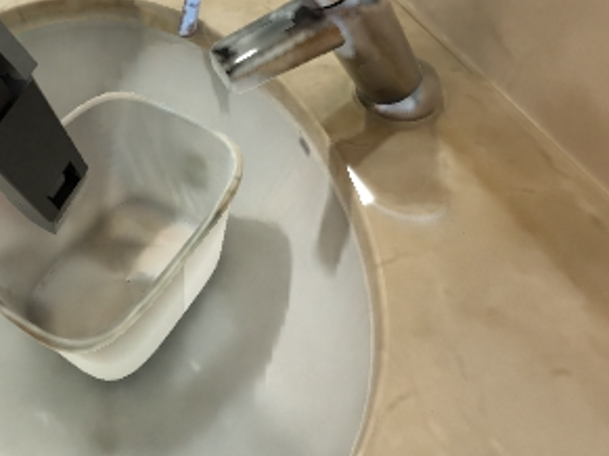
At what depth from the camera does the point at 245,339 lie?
0.364 m

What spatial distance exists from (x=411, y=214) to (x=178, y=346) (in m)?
0.198

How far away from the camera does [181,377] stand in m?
0.352

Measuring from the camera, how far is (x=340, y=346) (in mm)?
305

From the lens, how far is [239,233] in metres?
0.403

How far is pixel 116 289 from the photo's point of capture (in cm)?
36.5

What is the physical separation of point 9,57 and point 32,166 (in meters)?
0.061

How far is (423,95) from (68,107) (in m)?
0.300

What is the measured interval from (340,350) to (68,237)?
230 mm

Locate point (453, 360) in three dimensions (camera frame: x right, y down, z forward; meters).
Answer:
(0.064, 0.062, 0.255)

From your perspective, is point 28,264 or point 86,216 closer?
point 28,264

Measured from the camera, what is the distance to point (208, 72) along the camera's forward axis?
39.1 cm

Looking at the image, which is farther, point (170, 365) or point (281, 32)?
point (170, 365)

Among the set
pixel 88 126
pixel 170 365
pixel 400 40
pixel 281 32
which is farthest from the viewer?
pixel 170 365

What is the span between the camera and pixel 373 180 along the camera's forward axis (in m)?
0.305

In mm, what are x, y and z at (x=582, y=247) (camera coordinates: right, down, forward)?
(138, 10, 303)

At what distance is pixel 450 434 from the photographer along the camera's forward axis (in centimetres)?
23.6
